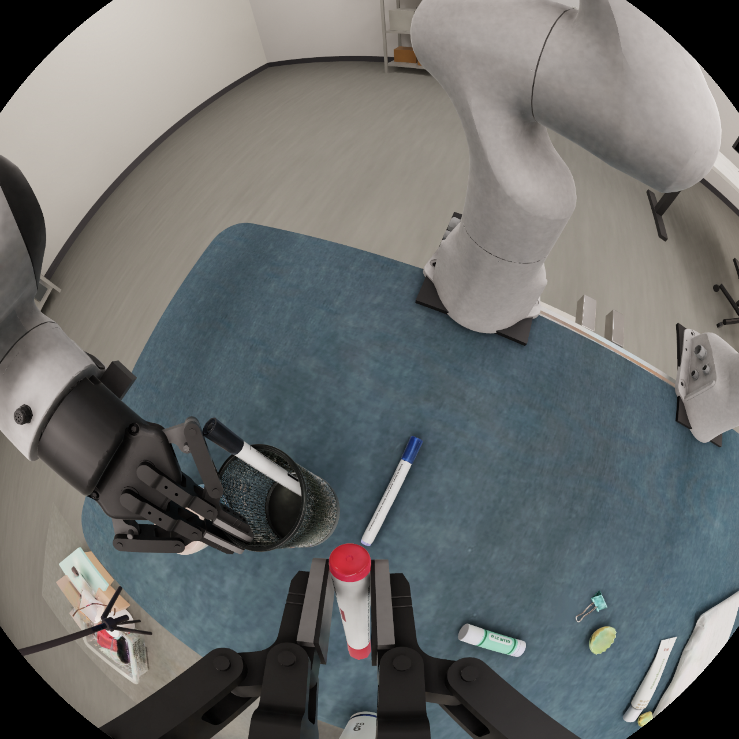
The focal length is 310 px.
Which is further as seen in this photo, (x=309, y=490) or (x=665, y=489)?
(x=665, y=489)

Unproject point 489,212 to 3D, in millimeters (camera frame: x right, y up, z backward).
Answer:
(110, 144, -245)

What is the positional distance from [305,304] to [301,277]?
2.07 inches

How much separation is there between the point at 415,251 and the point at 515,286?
113.5 centimetres

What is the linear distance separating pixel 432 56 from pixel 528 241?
0.613 feet

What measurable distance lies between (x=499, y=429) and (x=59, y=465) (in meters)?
0.440

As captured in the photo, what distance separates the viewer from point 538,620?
0.910 ft

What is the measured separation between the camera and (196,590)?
1.056 ft

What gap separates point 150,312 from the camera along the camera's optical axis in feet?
4.587

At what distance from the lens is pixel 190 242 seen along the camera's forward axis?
1537 millimetres

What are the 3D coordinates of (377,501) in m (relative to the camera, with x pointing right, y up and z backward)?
(0.010, -0.161, -0.355)

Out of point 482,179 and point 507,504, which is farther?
point 507,504

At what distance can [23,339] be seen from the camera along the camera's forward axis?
0.329 ft

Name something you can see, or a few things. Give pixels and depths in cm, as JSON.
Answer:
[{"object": "red-capped marker", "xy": [352, 578], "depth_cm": 8.9}, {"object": "blue-capped marker", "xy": [398, 471], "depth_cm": 35.1}, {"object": "black pen cup", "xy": [303, 519], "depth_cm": 21.1}, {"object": "black-capped marker", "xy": [269, 465], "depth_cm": 24.1}]

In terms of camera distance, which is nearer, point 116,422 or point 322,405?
point 116,422

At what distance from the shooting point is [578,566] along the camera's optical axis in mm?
297

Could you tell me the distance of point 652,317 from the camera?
1.165 m

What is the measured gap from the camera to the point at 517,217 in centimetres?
22.8
